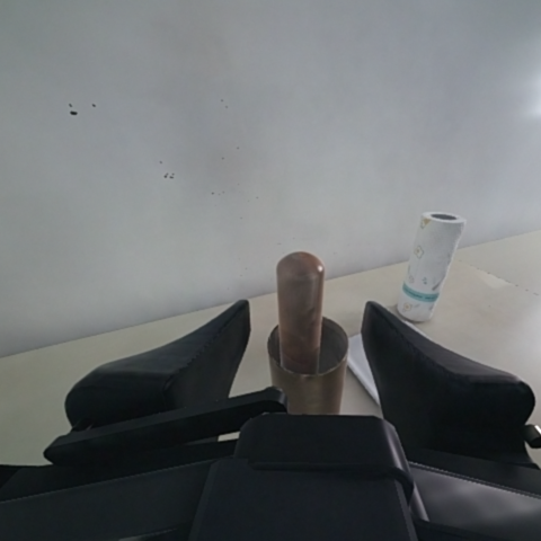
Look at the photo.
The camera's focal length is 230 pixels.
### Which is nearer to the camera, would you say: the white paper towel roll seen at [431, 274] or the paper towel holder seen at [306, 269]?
the paper towel holder

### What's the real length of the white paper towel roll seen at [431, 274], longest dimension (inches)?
9.8 in

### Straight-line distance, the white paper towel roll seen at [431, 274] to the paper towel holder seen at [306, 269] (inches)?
18.1 in

